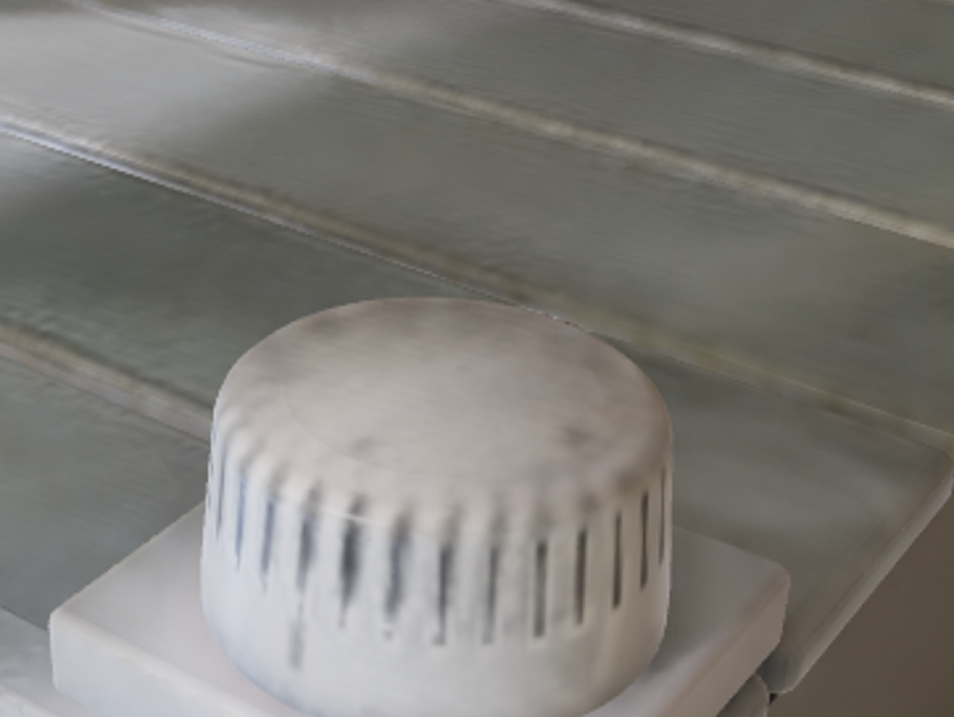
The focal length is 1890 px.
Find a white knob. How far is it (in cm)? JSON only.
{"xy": [420, 449], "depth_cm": 23.4}
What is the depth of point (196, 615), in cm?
25.8
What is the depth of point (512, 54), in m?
0.476
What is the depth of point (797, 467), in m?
0.315
